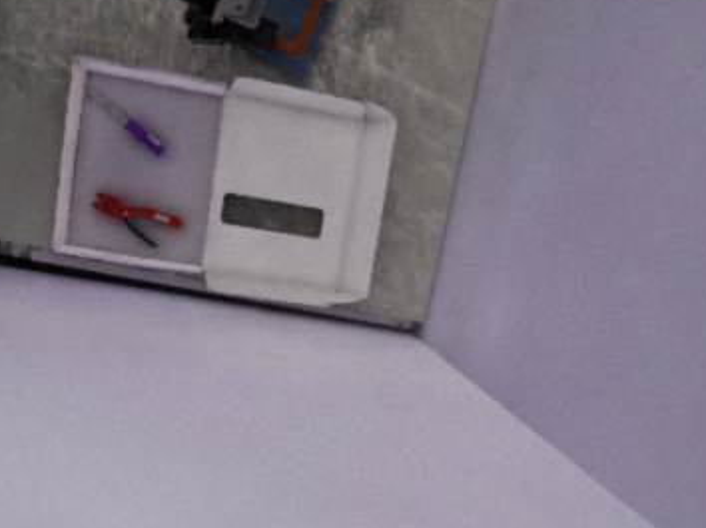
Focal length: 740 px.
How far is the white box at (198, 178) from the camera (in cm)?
108.7
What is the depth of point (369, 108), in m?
1.075
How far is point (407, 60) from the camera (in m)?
1.139
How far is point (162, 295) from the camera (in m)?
1.168
